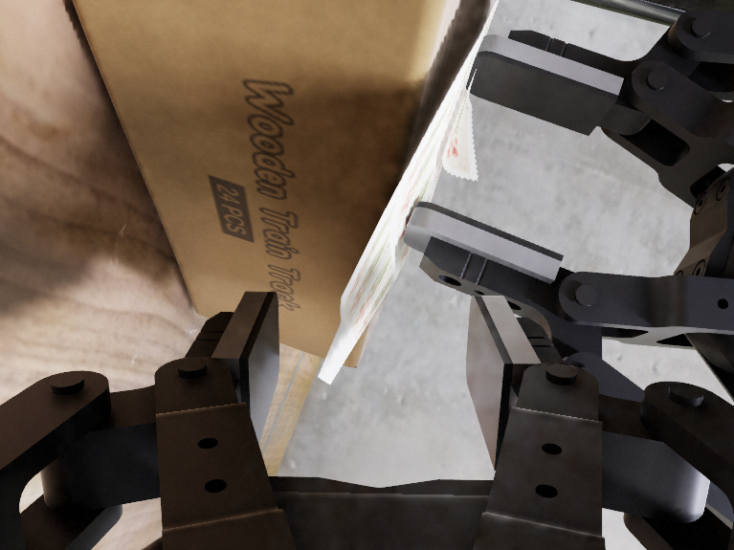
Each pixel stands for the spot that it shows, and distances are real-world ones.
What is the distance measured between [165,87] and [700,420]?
11.5 centimetres

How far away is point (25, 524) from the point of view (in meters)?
0.109

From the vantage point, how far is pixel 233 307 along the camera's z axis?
10.13 inches

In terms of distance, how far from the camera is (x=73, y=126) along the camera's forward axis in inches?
5.94

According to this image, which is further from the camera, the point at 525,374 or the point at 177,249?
the point at 177,249

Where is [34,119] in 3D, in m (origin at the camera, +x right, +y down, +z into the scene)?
(-0.064, -0.030, 0.137)

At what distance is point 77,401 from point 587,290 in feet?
0.368

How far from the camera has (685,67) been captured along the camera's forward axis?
0.184 m

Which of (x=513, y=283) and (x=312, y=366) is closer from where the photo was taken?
(x=513, y=283)

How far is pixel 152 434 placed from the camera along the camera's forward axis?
0.112 m

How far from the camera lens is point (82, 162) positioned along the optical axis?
16.0cm

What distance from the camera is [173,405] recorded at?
10.6 centimetres

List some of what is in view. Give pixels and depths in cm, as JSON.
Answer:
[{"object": "postage stamp", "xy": [465, 165], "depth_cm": 19.1}]

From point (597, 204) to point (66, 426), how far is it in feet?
3.085

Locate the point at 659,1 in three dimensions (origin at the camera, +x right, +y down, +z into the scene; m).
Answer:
(0.374, -0.350, 0.906)

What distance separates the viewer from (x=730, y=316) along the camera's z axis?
0.161 meters

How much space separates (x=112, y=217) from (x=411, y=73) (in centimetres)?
10.2

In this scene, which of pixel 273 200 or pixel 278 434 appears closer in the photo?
pixel 273 200
